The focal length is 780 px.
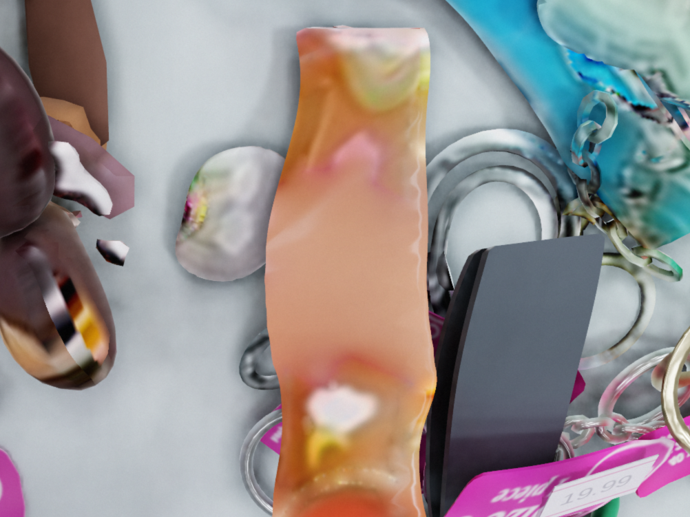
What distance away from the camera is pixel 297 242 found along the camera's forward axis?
12.4 centimetres

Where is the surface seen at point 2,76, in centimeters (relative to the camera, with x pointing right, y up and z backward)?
(-4.7, 2.5, -10.6)

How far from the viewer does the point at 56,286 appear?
0.374 ft

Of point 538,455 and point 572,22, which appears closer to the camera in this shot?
point 572,22

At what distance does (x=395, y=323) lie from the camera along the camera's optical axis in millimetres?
120

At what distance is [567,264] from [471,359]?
0.022 meters

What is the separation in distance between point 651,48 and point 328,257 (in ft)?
0.198

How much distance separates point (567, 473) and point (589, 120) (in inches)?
2.32

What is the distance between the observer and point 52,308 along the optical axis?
0.113 m

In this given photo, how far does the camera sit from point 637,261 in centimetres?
14.2

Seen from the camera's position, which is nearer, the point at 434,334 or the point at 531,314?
the point at 531,314

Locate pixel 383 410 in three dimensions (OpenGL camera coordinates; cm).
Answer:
(0.6, -2.3, -11.9)

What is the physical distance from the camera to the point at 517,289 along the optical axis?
0.117 metres

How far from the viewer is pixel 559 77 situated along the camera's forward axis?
133 millimetres

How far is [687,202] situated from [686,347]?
0.026 m

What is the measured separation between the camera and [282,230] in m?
0.125
